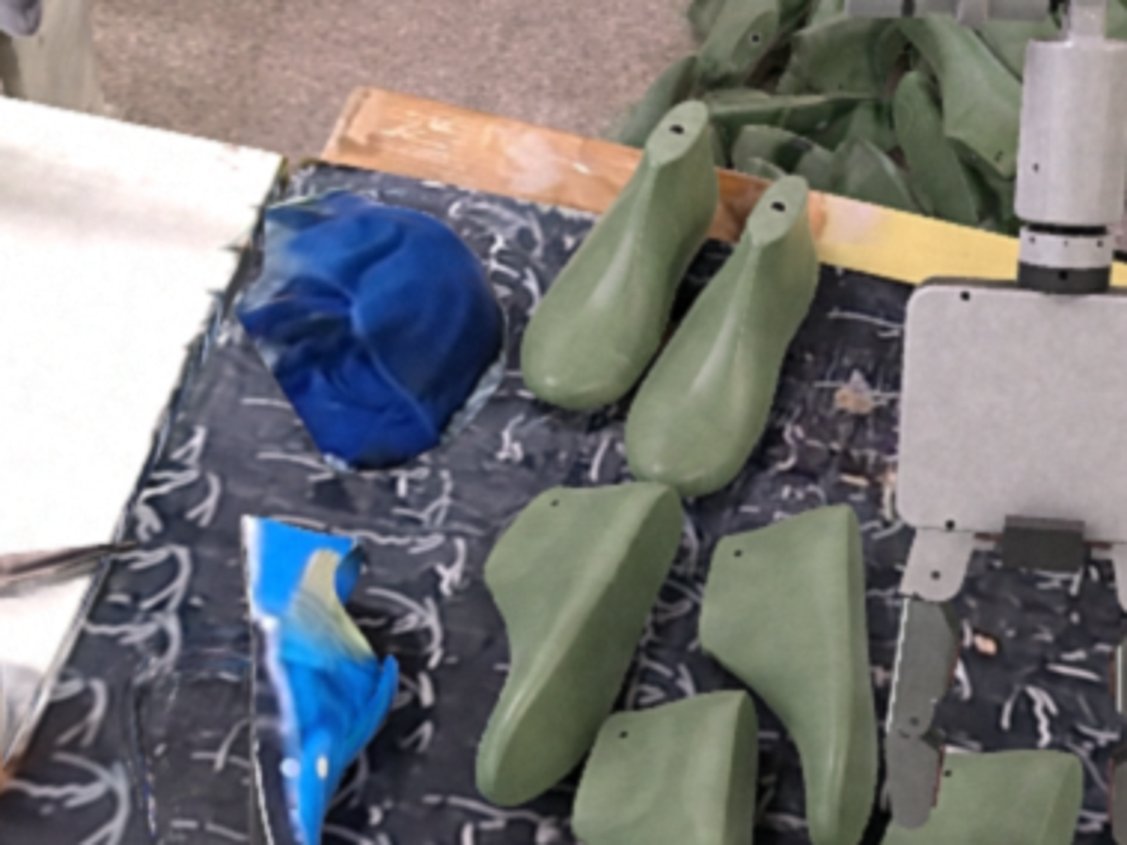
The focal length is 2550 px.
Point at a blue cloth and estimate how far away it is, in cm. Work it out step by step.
Location: (388, 310)
Edges: (274, 377), (475, 253)
Span in the image = √((475 − 274)² + (377 − 253)²) = 236 px
Actual span ≈ 16.2 cm
Depth = focal length × actual span ÷ span in the image = 2550 × 16.2 ÷ 236 = 175.0 cm
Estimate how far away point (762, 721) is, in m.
1.556
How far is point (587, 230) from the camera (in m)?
1.786
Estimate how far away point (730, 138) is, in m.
2.898
